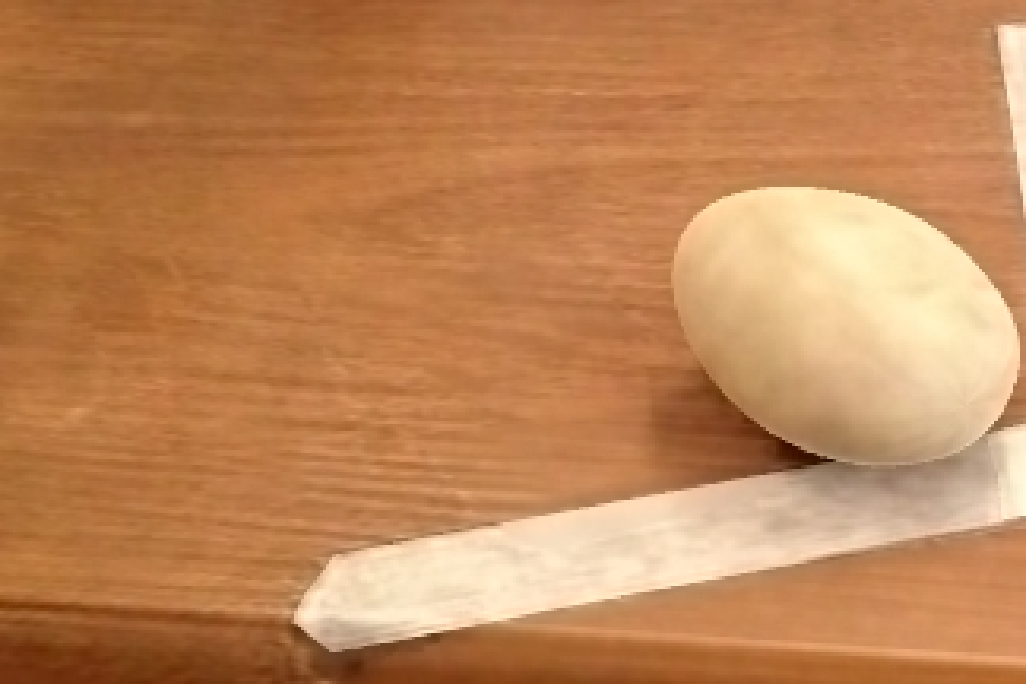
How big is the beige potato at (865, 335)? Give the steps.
Actual size: about 5.4 cm
Edge pixels: (678, 242), (1003, 405)
Size in the image = sqrt((1003 - 678)^2 + (405 - 242)^2) = 364 px
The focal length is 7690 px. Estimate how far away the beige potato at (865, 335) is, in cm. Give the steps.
Distance = focal length * actual size / size in the image = 7690 * 5.4 / 364 = 114.1 cm
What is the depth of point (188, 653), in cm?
107.3
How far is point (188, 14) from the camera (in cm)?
123.2
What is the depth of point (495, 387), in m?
1.135
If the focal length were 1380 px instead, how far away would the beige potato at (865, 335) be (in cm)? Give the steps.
Distance = focal length * actual size / size in the image = 1380 * 5.4 / 364 = 20.5 cm
